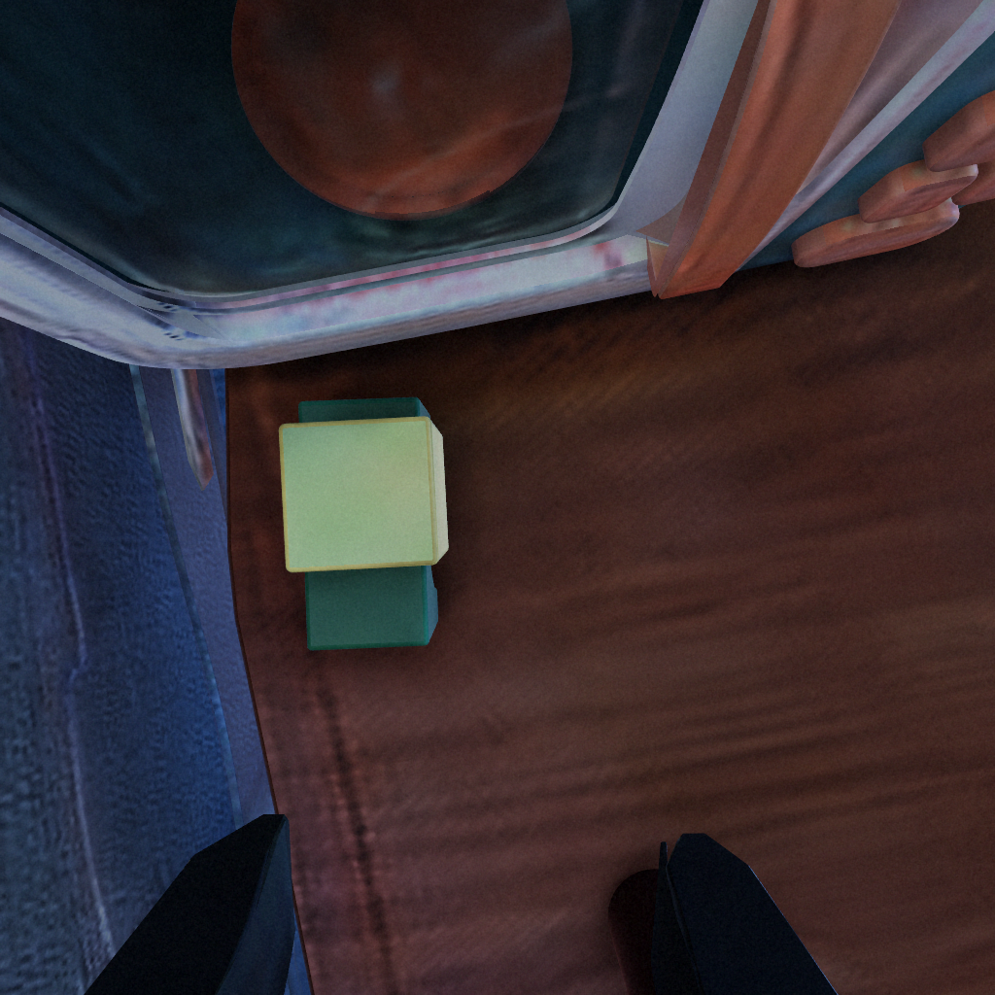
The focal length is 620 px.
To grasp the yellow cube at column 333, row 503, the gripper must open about 33 mm.
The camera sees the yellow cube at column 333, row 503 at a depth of 120 mm.
